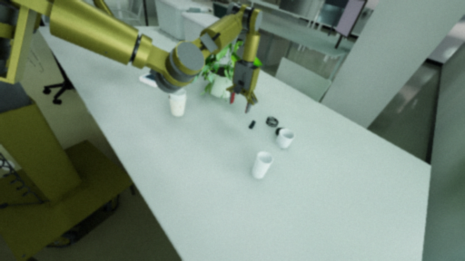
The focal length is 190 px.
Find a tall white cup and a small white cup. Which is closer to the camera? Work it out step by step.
Tall white cup: pixel (261, 168), depth ≈ 62.6 cm
Small white cup: pixel (288, 136), depth ≈ 83.8 cm
Comparison: 62.6 < 83.8
Answer: tall white cup
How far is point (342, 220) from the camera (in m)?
0.604
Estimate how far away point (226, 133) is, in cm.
82.3
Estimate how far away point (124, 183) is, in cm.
105.8
